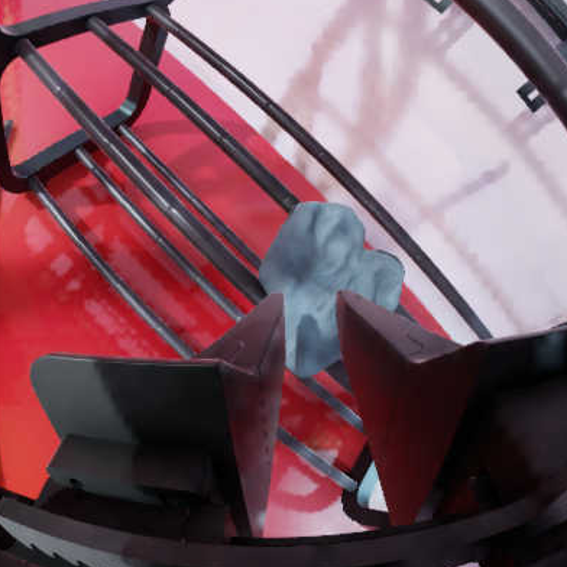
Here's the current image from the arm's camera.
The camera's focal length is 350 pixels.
farther one between the spot at pixel column 324, row 263 and the spot at pixel column 138, row 220:
spot at pixel column 138, row 220
distance from camera to the spot at pixel column 182, row 408 (cm):
4.0
the spot at pixel column 363, row 447 depth (cm):
34.1
